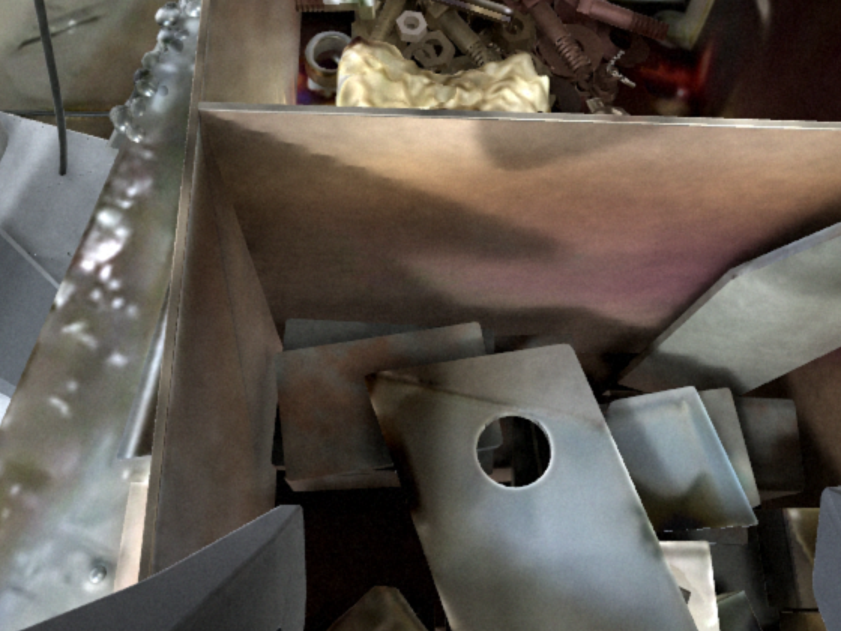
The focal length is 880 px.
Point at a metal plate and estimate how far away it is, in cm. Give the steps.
Position in the image: (586, 603)
Endpoints: (429, 566), (636, 493)
Span in pixels = sqrt((636 - 429)^2 + (566 - 493)^2) = 219 px
Actual span: about 5.0 cm
Depth = focal length * actual span / span in pixels = 880 * 5.0 / 219 = 20.1 cm
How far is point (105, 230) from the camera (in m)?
0.29
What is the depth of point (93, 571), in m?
0.25
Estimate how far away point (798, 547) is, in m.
0.21
